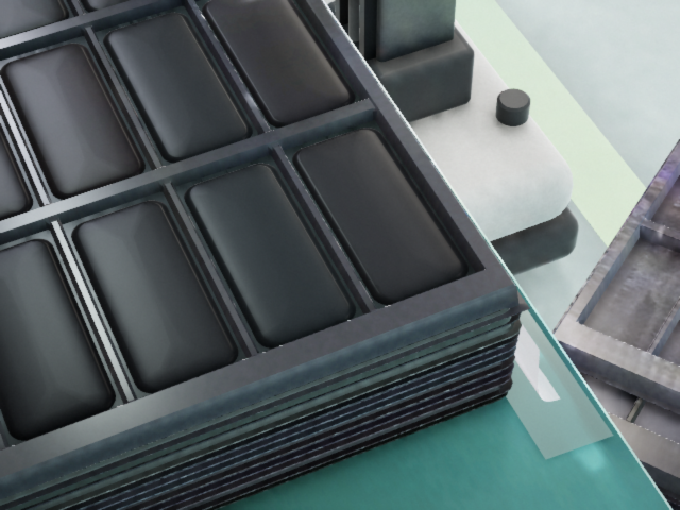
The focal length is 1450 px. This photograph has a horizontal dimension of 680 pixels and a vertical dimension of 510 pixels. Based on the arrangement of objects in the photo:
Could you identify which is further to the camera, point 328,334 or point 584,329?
point 584,329

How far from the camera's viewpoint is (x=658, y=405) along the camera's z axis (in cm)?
105.8

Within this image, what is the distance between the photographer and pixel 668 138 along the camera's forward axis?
6.518 feet

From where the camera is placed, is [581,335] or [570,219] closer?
[581,335]

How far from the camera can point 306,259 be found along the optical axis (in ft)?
2.412

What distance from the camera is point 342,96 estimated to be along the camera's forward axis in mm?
811

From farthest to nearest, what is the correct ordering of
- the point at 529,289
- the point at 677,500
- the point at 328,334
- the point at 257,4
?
1. the point at 529,289
2. the point at 677,500
3. the point at 257,4
4. the point at 328,334

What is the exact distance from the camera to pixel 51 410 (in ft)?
2.230

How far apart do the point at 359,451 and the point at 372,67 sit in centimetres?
97.6

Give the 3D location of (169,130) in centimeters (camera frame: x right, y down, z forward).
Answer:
(-9.4, -6.9, 79.7)

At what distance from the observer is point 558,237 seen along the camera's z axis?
1.749 metres

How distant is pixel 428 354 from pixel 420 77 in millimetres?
1001

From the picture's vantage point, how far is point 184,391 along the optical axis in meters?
0.678

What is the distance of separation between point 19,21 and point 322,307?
11.13 inches

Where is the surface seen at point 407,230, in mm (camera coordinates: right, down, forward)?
(35, -13, 746)

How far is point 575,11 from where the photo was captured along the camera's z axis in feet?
7.085

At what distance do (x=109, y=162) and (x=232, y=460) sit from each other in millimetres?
181

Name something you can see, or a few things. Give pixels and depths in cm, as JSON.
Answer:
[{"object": "housing", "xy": [62, 105], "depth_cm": 81.1}, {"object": "black tray", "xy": [468, 298], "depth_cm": 71.0}]
